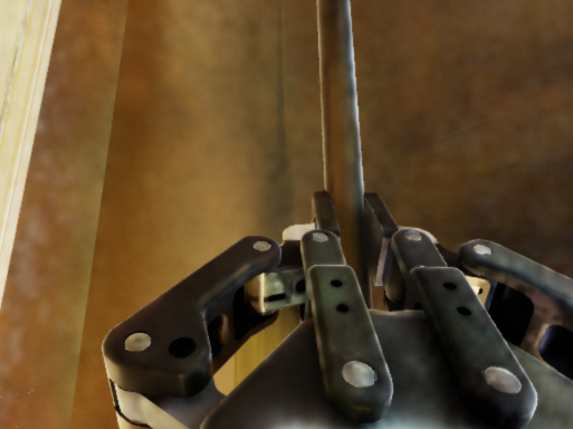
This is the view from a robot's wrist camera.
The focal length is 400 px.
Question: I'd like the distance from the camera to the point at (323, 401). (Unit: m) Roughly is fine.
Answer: The camera is separated from the point at (323, 401) by 0.08m.

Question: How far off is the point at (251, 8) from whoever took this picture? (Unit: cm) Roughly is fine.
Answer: The point at (251, 8) appears at a camera distance of 76cm.

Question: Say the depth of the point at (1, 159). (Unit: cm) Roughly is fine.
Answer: From where the picture was taken, the point at (1, 159) is about 80cm away.

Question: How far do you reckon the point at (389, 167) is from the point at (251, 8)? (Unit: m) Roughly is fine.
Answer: The segment joining the point at (389, 167) and the point at (251, 8) has a length of 0.46m.

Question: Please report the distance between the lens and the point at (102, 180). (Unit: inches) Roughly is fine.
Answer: The estimated depth of the point at (102, 180) from the camera is 39in.

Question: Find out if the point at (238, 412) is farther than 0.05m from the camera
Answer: yes

